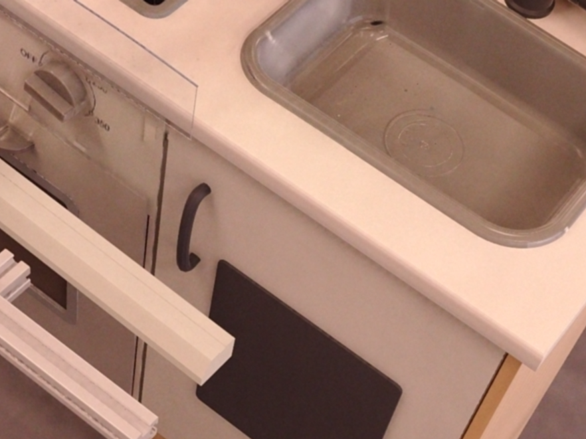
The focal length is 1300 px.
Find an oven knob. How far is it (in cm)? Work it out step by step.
Pixel: (69, 87)
Opposite edges: (37, 69), (80, 111)
Size in pixels = sqrt((80 - 37)**2 + (111 - 69)**2) = 60 px
Actual size ~ 4.0 cm
Distance = focal length * actual size / size in pixels = 1300 * 4.0 / 60 = 86.7 cm
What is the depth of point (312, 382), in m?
0.943
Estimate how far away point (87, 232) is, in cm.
75.1
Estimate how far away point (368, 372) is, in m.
0.888
